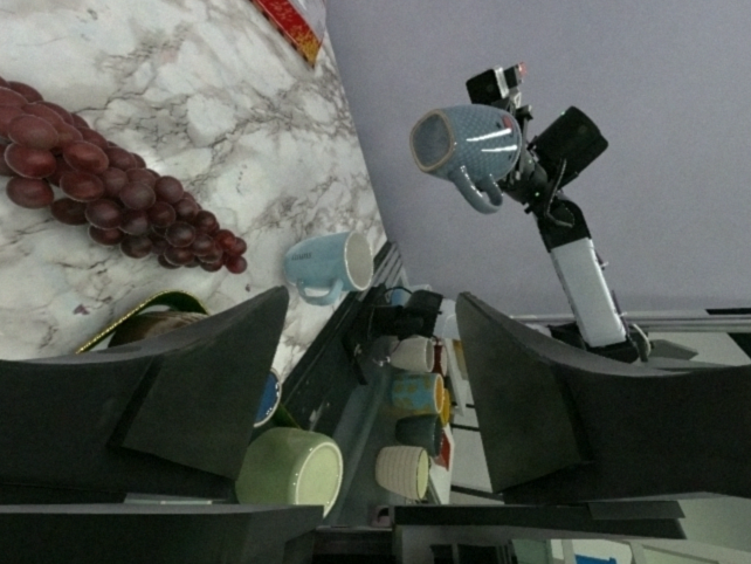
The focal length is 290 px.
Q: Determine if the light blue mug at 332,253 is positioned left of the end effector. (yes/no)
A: Yes
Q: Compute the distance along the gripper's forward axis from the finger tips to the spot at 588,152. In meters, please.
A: Roughly 0.268 m
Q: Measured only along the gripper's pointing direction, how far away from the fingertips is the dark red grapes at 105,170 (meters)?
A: Roughly 0.107 m
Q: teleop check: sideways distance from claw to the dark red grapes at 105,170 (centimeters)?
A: Left: 19.9 cm
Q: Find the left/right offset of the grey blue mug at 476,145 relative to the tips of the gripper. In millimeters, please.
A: Right: 74 mm
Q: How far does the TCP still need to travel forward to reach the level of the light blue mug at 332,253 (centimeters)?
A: Roughly 16.5 cm
